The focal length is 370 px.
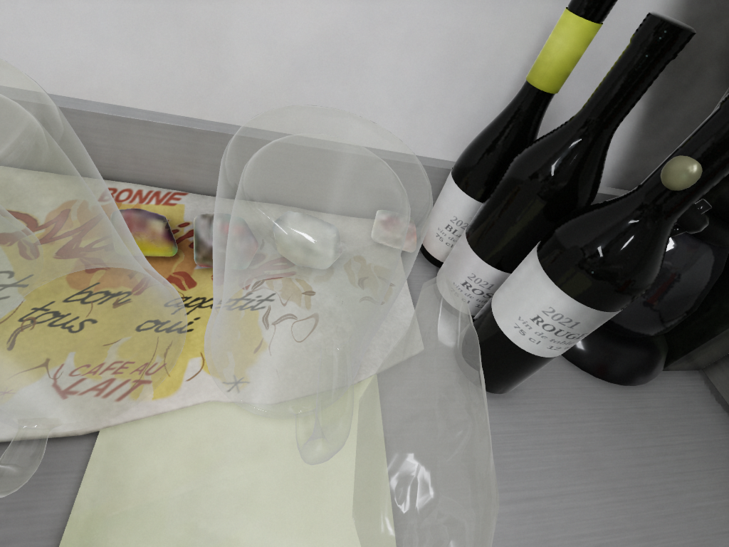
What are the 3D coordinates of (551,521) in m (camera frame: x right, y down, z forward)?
(0.154, 0.204, 0.306)

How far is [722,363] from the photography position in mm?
452

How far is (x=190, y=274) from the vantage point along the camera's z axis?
36.2 centimetres

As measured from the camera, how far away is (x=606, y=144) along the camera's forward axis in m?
0.28

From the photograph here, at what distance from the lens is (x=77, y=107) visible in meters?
0.34

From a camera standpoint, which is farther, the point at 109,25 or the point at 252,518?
the point at 109,25

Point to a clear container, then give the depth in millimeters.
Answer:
(290, 186), 161 millimeters

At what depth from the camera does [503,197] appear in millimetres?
320

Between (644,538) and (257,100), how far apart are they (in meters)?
0.53

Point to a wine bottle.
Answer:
(566, 276)

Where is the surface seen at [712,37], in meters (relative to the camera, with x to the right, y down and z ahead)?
(0.352, -0.239, 0.376)

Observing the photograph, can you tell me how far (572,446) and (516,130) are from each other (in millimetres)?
303

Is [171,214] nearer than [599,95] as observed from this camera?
No

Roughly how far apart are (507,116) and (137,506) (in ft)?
1.38

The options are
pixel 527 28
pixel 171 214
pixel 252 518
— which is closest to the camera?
pixel 252 518

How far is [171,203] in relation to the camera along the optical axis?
0.40 m

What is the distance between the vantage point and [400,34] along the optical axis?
0.34 metres

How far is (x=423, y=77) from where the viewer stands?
0.37 m

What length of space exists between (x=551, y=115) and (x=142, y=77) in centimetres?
42.2
